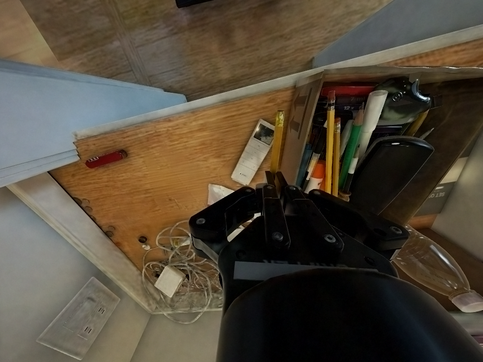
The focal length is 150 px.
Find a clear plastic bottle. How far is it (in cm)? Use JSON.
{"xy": [432, 270], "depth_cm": 21.2}
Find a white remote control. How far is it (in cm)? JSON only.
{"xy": [242, 169], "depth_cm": 30.2}
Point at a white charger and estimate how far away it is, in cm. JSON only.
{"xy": [170, 278], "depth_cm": 45.7}
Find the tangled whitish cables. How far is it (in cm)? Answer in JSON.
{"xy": [187, 276], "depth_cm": 48.8}
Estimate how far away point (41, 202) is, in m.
0.318
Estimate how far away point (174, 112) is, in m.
0.273
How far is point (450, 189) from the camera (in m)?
0.320
